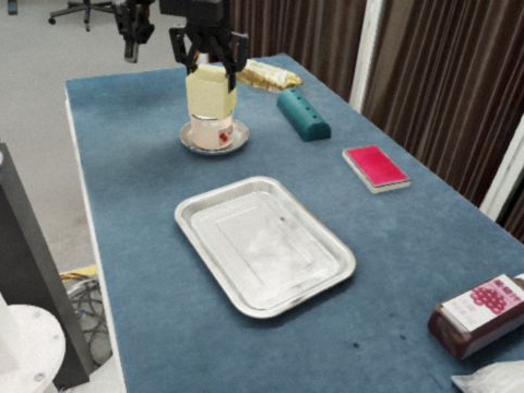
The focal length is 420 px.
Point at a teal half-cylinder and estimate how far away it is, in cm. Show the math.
Position in the image: (306, 117)
Endpoints: (292, 126), (313, 108)
Size in the image = √((313 − 292)² + (126 − 108)²) = 28 px
Actual size ≈ 5.8 cm
Depth = focal length × actual size / size in the image = 420 × 5.8 / 28 = 87.0 cm
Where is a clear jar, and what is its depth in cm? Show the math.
Position in the image: (218, 141)
Endpoints: (192, 134), (232, 133)
Size in the image = √((232 − 192)² + (134 − 133)²) = 40 px
Actual size ≈ 7.5 cm
Depth = focal length × actual size / size in the image = 420 × 7.5 / 40 = 78.8 cm
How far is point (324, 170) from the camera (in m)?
0.78
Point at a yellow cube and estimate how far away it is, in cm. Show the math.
Position in the image: (199, 86)
Endpoints: (207, 116), (215, 65)
Size in the image = √((215 − 207)² + (116 − 65)²) = 52 px
Actual size ≈ 9.6 cm
Depth = focal length × actual size / size in the image = 420 × 9.6 / 52 = 77.5 cm
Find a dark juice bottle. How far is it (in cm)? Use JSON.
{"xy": [495, 313], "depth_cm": 48.6}
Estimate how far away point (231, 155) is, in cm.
80.6
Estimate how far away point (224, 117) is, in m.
0.77
